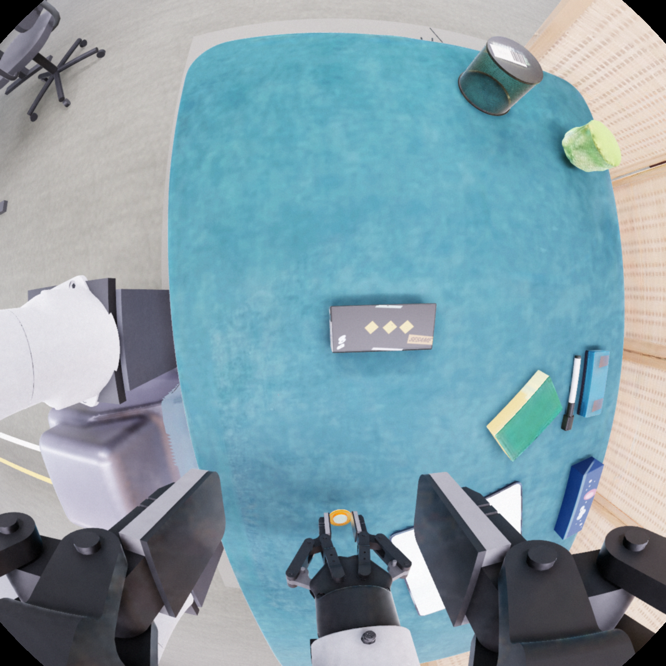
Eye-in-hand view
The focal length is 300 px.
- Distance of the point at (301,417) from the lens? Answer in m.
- Roughly 0.357 m.
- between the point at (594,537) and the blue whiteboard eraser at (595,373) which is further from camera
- The point at (594,537).
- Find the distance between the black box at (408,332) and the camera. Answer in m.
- Roughly 0.313 m.
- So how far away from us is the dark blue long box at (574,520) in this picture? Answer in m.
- Roughly 0.357 m.
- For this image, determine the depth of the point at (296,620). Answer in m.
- Roughly 0.412 m.
